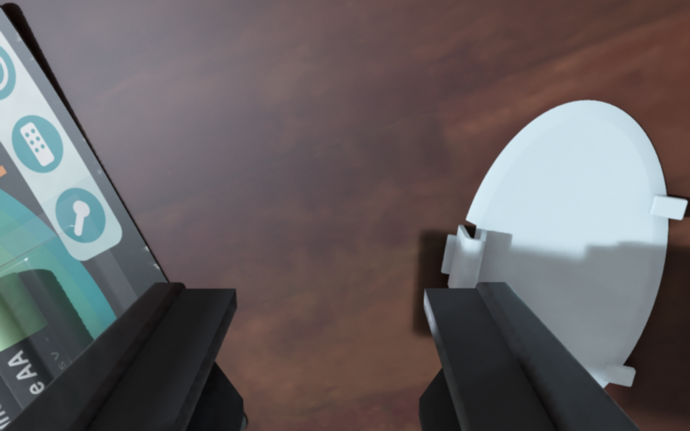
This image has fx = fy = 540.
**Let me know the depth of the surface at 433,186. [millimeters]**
109

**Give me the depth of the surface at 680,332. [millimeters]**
105

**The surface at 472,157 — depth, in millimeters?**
106

